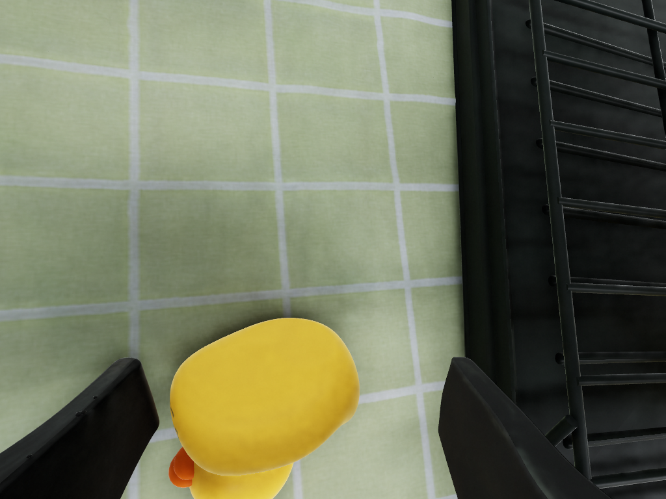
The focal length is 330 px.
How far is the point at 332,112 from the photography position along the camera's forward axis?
133 millimetres

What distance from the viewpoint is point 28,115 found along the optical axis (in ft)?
0.338

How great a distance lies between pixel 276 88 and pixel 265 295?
79 mm

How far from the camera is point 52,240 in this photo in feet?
0.329

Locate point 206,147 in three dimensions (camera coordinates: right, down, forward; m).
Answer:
(-0.045, -0.036, 0.117)

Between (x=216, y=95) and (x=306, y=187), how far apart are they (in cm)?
4.6

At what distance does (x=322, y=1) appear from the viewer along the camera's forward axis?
140 mm

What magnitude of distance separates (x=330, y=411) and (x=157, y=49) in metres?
0.131

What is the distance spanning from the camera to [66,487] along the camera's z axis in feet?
0.191

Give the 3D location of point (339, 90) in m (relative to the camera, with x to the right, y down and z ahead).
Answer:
(0.003, -0.064, 0.135)

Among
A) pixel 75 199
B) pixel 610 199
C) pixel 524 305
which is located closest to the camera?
pixel 75 199

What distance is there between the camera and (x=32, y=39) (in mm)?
107

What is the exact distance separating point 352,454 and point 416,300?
0.193ft

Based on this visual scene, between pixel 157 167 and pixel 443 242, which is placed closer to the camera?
pixel 157 167

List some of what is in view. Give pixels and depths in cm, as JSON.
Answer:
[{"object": "yellow toy duck", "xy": [250, 416], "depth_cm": 6.9}, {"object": "black dish rack", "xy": [580, 444], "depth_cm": 9.7}]

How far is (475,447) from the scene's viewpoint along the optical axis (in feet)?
0.220

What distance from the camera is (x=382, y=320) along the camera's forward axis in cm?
12.5

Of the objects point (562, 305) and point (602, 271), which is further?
point (602, 271)
